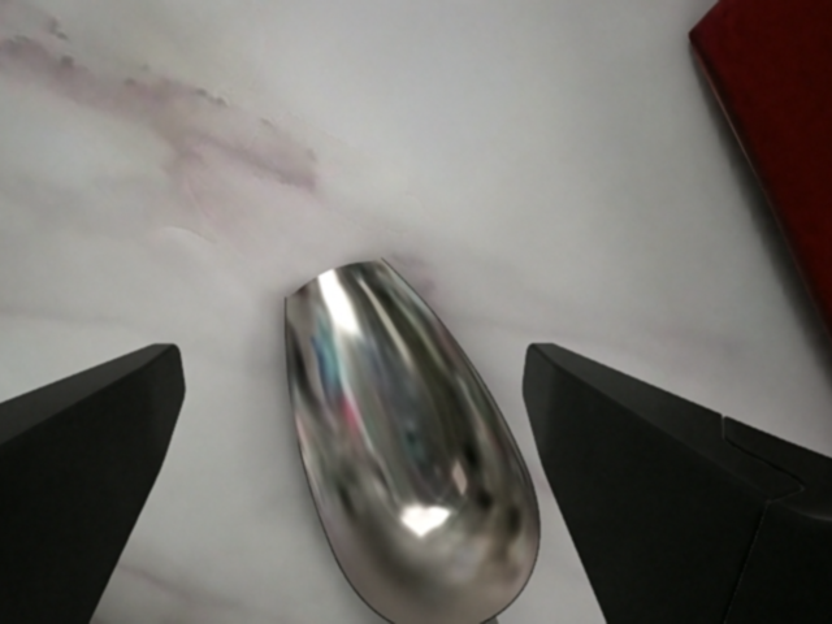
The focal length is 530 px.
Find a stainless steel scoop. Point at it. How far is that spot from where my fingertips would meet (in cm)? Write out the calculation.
Where the fingertips would meet: pixel (353, 372), depth: about 9.6 cm
Stainless steel scoop: pixel (402, 456), depth: about 29.0 cm
Ahead = object depth - fingertip depth = 29.0 - 9.6 = 19.4 cm
Right of the fingertips: about 2.1 cm
Down from the fingertips: about 6.8 cm
Total distance = sqrt(ahead^2 + right^2 + down^2) = sqrt(19.4^2 + 2.1^2 + 6.8^2) = 20.7 cm
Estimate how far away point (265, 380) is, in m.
0.288
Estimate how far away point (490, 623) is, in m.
0.230
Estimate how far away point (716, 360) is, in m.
0.322
